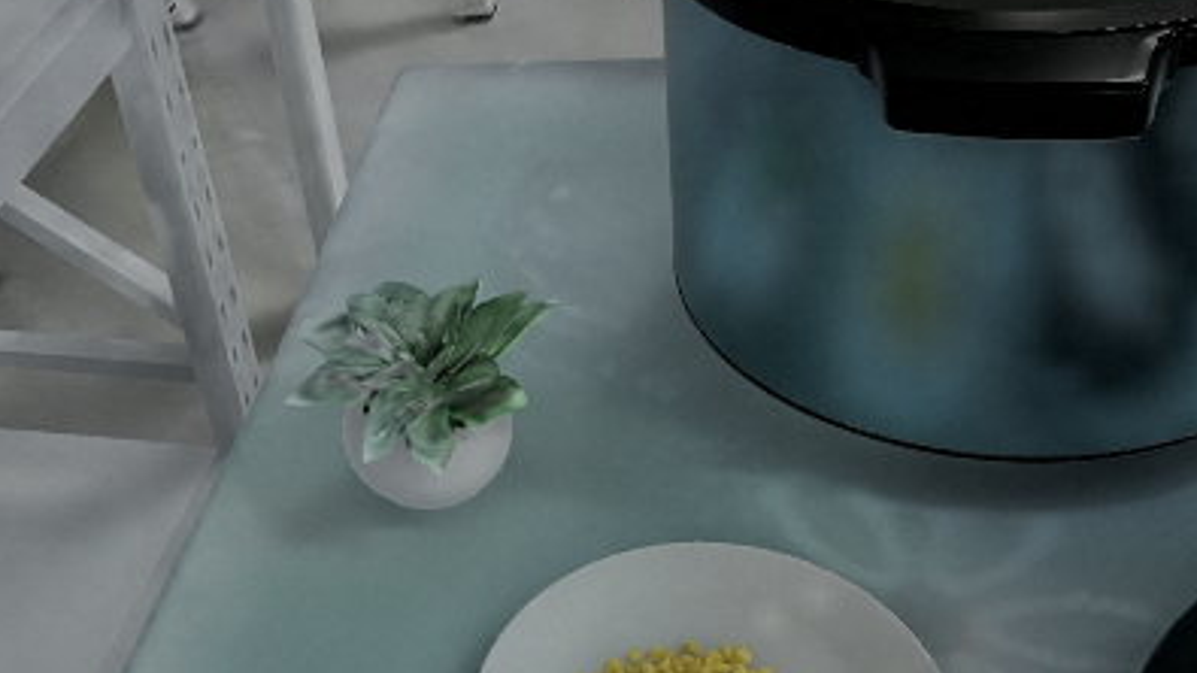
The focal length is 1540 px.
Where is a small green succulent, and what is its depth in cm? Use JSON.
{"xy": [456, 428], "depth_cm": 58.8}
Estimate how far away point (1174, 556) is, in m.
0.538
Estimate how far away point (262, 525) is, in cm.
62.1
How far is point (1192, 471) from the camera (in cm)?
56.9
